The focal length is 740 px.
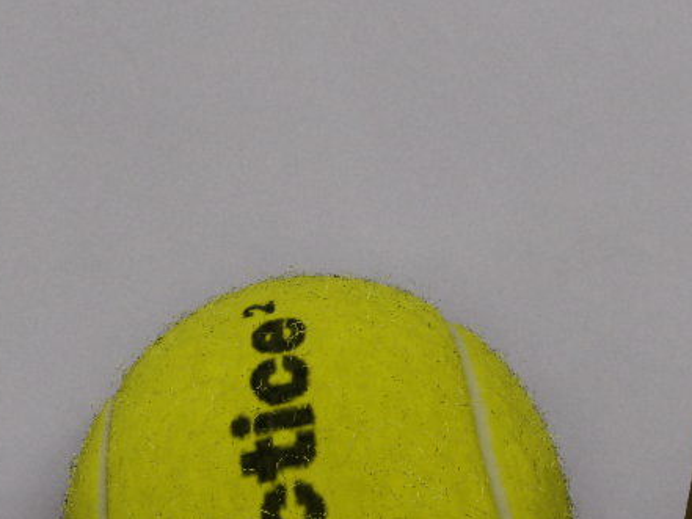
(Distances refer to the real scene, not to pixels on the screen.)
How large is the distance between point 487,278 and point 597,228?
30 mm

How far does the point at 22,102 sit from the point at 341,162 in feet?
0.28

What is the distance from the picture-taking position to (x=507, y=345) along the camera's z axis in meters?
0.15

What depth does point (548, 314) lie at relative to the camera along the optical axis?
0.519 feet

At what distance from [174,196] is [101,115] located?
3.4cm

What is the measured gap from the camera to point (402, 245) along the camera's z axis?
0.547 feet

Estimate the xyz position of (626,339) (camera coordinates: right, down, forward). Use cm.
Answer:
(5.8, 1.7, 15.5)

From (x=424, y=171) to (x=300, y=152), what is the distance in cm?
3.1

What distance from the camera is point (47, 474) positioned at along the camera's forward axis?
138 millimetres

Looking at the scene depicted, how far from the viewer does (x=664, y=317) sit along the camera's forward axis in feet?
0.52

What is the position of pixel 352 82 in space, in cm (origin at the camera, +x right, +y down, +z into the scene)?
(0.2, -4.7, 19.3)

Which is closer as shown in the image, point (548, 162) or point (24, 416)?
point (24, 416)

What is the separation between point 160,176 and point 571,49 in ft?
0.38

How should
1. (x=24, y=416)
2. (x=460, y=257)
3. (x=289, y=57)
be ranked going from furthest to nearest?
1. (x=289, y=57)
2. (x=460, y=257)
3. (x=24, y=416)

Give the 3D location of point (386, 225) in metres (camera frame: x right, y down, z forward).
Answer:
(0.009, -0.008, 0.170)

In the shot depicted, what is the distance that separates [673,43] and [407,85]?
7.6 cm

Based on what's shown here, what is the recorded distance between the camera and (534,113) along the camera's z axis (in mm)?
188

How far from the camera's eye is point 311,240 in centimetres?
16.7

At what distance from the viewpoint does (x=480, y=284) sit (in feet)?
0.53

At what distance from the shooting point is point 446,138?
0.602ft

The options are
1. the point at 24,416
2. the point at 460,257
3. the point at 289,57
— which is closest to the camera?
the point at 24,416
